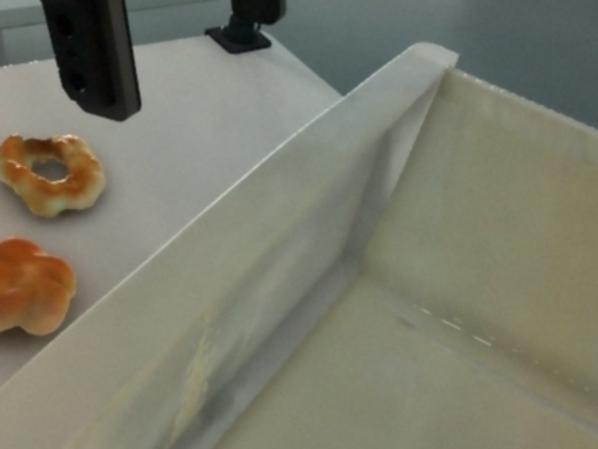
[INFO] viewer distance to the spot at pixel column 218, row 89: 32.3in
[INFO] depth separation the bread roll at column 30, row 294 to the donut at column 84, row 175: 5.2in
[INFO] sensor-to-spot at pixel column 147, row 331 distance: 6.9in
